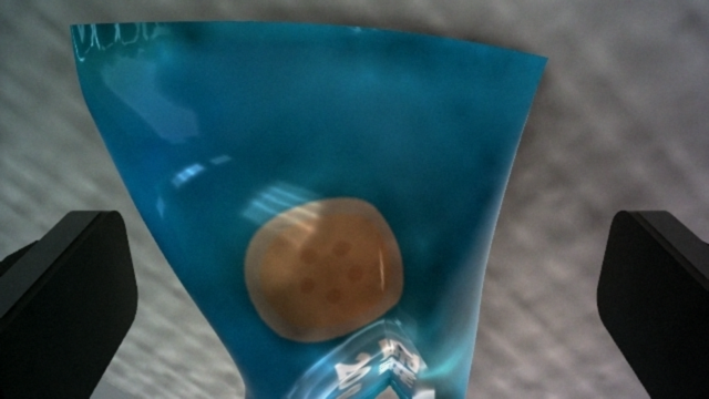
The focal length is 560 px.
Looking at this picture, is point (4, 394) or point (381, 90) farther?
point (381, 90)

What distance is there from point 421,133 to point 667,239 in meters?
0.039

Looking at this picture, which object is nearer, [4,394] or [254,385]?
[4,394]

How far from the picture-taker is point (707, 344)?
0.070 metres

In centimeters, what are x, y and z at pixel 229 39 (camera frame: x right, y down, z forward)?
(-1.8, -2.3, 8.0)

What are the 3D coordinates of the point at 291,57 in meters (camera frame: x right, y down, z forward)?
(-0.009, -0.020, 0.080)

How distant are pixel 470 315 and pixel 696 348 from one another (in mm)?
36

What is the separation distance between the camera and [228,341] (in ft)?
0.280

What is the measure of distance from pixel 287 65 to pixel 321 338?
40mm

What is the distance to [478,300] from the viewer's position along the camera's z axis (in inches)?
4.08

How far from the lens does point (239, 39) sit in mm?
80

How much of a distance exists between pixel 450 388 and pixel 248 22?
80 millimetres

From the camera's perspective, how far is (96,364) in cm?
8.5

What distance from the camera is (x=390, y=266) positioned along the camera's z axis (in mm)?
79

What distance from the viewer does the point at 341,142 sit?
3.07 inches

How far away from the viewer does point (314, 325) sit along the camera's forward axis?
0.270ft
